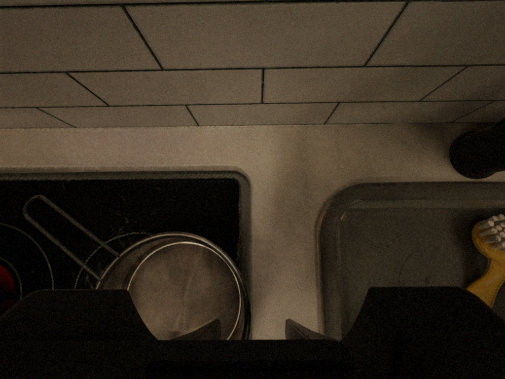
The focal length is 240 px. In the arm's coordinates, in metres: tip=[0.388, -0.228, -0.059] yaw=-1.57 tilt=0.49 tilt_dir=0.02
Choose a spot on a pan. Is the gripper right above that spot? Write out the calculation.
Pan: at (169, 297)
Where the gripper would land: (253, 305)
Offset right in the picture ≈ -0.059 m
Offset up in the picture ≈ 0.008 m
Picture right, in the arm's axes = (cos(yaw), sin(yaw)) = (cos(-1.57), sin(-1.57)) = (0.001, -1.000)
Picture up, in the arm's axes = (-sin(yaw), cos(yaw)) = (1.000, 0.001)
Move = offset right * picture right + offset up * picture up = -0.059 * (0.001, -1.000) + 0.008 * (1.000, 0.001) = (0.008, 0.059) m
New position = tip + move = (0.388, -0.228) + (0.008, 0.059) = (0.396, -0.169) m
Length of the move = sqrt(0.008^2 + 0.059^2) = 0.060 m
Lined up (within 0.02 m)? 0.060 >= 0.02, so no
